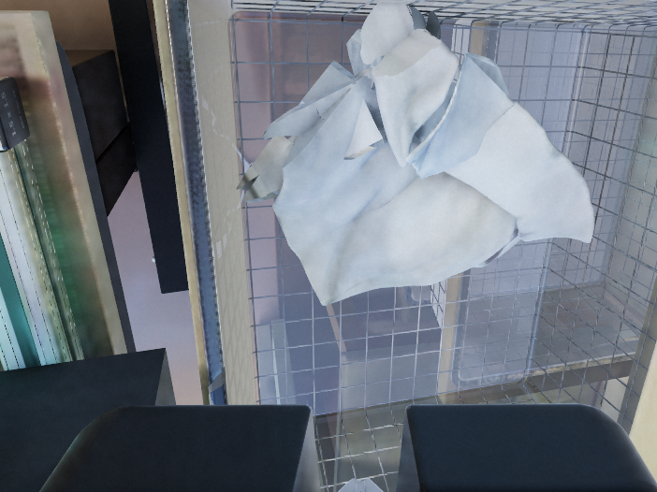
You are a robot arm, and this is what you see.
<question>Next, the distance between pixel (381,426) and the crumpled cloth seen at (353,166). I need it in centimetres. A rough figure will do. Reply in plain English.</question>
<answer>A straight line from pixel (381,426) to the crumpled cloth seen at (353,166) would be 36 cm long.</answer>
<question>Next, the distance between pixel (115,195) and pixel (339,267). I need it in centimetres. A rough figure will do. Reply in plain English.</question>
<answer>A straight line from pixel (115,195) to pixel (339,267) would be 54 cm long.</answer>
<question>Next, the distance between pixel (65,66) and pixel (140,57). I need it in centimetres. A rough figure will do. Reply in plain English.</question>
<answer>A straight line from pixel (65,66) to pixel (140,57) would be 69 cm long.</answer>
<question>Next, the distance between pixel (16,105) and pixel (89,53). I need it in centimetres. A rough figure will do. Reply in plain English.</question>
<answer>A straight line from pixel (16,105) to pixel (89,53) would be 69 cm long.</answer>
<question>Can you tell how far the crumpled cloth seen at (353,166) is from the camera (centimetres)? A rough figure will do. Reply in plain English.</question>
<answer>From the lens, the crumpled cloth seen at (353,166) is about 44 cm away.</answer>
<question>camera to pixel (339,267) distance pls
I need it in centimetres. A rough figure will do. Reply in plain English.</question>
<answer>The z-distance from the camera to pixel (339,267) is 55 cm.</answer>
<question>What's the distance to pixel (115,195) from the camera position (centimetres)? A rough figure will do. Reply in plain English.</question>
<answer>The depth at pixel (115,195) is 93 cm.</answer>
